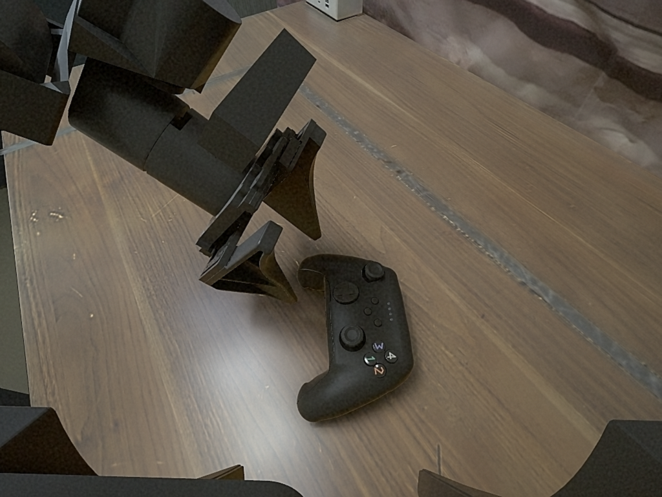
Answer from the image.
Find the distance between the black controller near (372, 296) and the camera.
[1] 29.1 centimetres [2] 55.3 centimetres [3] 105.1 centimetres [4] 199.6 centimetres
1
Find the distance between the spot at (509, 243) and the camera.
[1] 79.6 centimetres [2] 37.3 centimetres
2
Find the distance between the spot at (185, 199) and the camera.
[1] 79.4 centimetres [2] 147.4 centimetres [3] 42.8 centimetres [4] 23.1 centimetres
3
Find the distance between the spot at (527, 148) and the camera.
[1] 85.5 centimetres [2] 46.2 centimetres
2
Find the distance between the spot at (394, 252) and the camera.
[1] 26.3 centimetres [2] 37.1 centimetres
2
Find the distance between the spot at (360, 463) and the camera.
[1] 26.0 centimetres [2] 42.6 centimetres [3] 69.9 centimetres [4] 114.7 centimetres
1
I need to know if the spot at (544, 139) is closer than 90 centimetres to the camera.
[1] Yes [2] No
1
